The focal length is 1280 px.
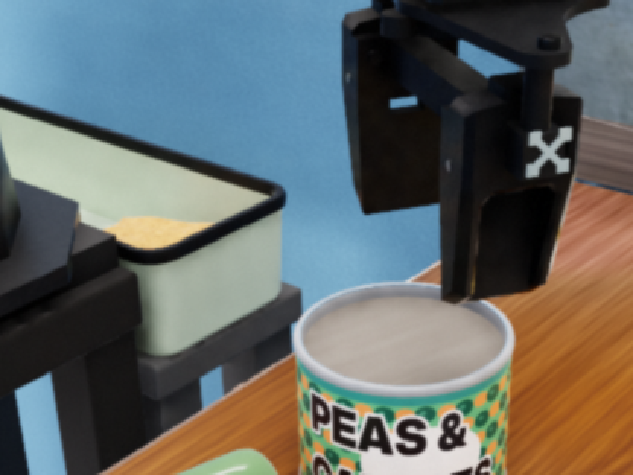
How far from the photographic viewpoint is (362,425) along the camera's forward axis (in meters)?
0.354

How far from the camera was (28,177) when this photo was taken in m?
0.767

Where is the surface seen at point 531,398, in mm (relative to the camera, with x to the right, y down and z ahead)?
(74, 55, 436)

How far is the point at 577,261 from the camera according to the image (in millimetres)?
530

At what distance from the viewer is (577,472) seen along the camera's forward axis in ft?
1.299

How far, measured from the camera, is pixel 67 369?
57.3 centimetres

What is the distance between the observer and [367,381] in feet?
1.175

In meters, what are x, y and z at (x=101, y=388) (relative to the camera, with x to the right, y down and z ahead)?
(-0.097, 0.068, 0.571)

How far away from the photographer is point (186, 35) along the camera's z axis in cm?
74.2

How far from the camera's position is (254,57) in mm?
715

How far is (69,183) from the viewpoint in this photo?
741 mm

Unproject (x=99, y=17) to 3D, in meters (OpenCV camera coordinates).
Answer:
(-0.130, -0.131, 0.781)
